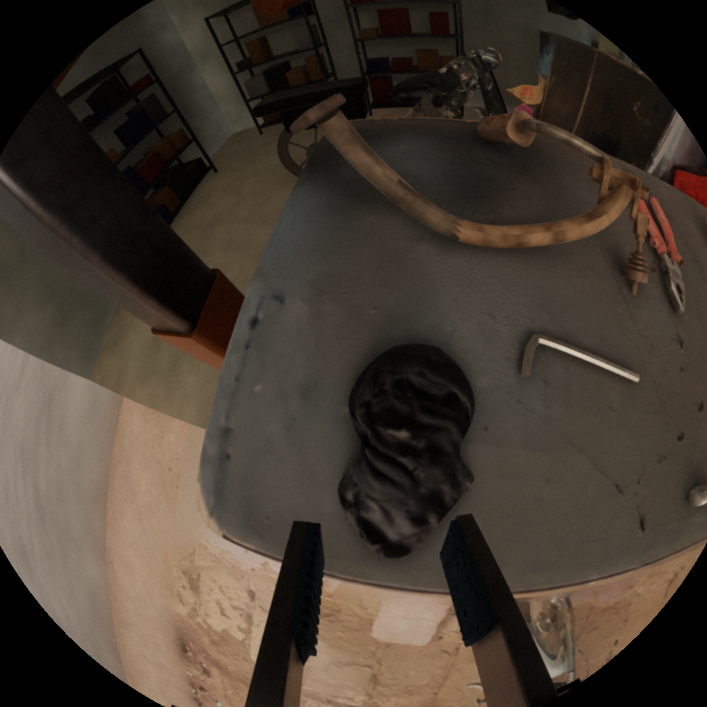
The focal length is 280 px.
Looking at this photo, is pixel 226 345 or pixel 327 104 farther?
pixel 226 345

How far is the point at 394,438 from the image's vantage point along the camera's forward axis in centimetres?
14.6

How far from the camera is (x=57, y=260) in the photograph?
0.21 meters

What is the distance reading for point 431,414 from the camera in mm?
150

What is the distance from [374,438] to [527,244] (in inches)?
7.92

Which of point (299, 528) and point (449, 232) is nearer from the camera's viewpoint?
point (299, 528)

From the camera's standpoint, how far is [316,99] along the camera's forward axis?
1107mm

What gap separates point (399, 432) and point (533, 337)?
122 millimetres

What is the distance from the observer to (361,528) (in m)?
0.15

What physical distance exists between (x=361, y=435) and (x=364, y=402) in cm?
2.2

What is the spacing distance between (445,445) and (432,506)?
0.04 meters

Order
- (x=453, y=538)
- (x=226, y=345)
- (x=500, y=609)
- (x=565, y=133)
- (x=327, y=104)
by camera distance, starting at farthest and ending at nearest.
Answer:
(x=226, y=345) → (x=565, y=133) → (x=327, y=104) → (x=453, y=538) → (x=500, y=609)

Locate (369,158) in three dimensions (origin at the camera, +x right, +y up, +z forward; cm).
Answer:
(1.2, 14.3, 16.9)

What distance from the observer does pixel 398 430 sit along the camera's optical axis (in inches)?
5.75

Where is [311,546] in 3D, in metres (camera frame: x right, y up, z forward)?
(-0.013, -0.058, 0.068)

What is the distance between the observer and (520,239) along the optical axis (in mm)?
192

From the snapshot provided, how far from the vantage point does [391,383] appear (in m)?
0.16
